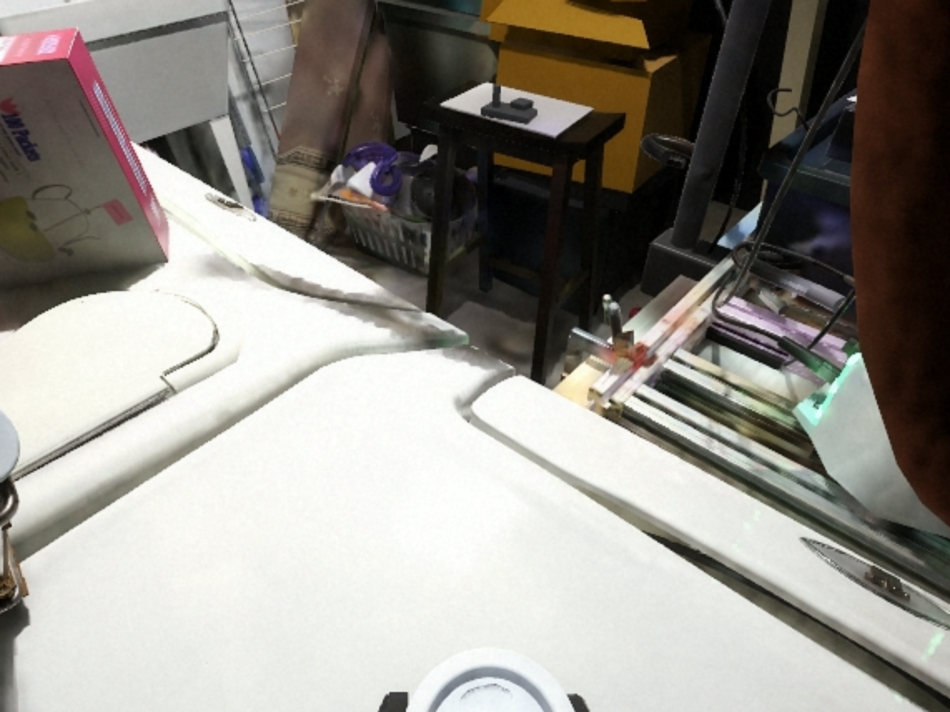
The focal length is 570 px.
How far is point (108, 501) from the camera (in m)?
0.31
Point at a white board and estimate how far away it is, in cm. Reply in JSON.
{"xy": [563, 118], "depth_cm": 129.8}
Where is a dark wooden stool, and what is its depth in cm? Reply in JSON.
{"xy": [561, 147], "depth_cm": 125.1}
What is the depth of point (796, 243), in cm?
65.9
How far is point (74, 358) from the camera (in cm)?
35.2
